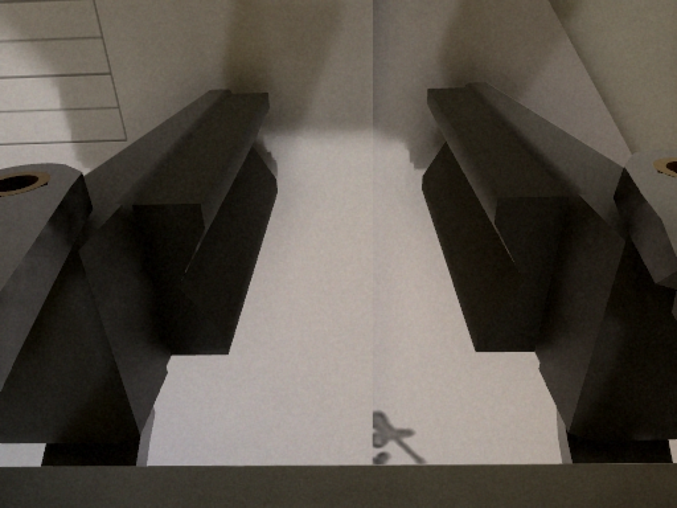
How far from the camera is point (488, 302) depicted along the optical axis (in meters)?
0.063

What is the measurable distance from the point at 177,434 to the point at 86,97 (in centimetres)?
10.2

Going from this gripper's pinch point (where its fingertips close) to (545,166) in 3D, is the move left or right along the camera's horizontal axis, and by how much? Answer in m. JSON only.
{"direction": "right", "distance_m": 0.023}

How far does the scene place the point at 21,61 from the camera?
0.105m

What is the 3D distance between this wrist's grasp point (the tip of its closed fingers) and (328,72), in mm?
16

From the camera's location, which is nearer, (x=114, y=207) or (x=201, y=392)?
(x=114, y=207)

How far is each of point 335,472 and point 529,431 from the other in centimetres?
15.6

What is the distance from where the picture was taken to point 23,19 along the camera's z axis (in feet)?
0.331

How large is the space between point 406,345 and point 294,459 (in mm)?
56

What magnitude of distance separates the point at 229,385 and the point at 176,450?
3.3cm

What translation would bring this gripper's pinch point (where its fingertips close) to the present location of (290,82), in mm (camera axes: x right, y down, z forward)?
(-12, -13, 1)

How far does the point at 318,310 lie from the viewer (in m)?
0.134

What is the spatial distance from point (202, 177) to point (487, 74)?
0.240 ft

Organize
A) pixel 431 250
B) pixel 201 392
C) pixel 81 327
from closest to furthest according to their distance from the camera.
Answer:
pixel 81 327, pixel 431 250, pixel 201 392

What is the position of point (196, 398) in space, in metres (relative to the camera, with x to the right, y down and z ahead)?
(-0.043, 0.043, 0.149)

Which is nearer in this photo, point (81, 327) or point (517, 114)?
point (81, 327)

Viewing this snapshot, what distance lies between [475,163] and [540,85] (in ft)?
0.192

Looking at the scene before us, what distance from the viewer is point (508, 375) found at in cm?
14.7

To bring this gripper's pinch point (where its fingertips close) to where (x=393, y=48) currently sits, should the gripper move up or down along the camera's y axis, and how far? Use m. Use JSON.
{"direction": "up", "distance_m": 0.020}

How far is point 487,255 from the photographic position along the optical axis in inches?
2.69

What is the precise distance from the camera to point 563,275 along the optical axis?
5.4 centimetres

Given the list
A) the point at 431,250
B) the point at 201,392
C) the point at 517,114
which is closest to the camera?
the point at 517,114

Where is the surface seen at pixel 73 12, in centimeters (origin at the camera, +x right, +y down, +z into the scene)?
(-5.3, -4.9, 10.0)

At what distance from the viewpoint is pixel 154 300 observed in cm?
6.0

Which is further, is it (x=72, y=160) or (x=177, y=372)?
(x=177, y=372)

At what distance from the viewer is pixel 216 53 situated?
0.339 ft

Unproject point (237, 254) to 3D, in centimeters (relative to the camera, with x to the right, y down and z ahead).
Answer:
(-1.6, 0.0, 7.6)
